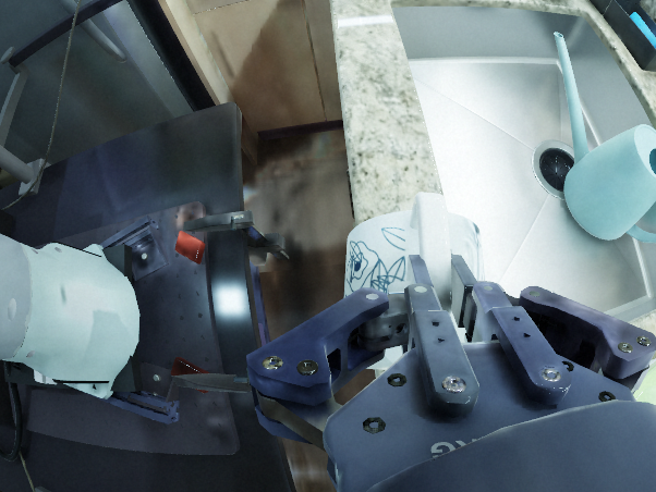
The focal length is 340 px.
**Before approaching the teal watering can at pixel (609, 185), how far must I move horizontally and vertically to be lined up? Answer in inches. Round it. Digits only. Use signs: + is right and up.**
[+12, +0]

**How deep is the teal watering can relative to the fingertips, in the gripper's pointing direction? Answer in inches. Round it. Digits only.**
9

